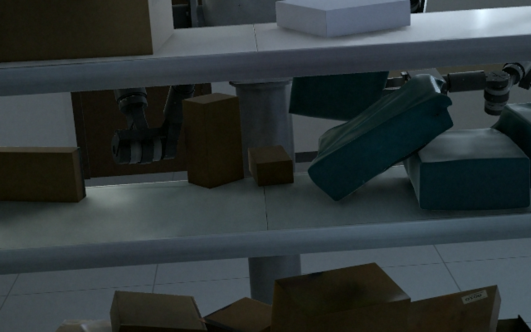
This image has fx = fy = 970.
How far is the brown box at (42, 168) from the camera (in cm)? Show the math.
Real size ~ 12.4 cm
Endpoints: (42, 201), (43, 147)
Size in the image = sqrt((43 - 42)**2 + (201 - 147)**2) = 54 px
Depth = focal length * real size / size in the image = 970 * 12.4 / 54 = 222.7 cm
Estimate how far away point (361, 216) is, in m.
1.98
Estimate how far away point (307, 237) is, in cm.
192.7
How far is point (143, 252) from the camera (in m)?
1.92
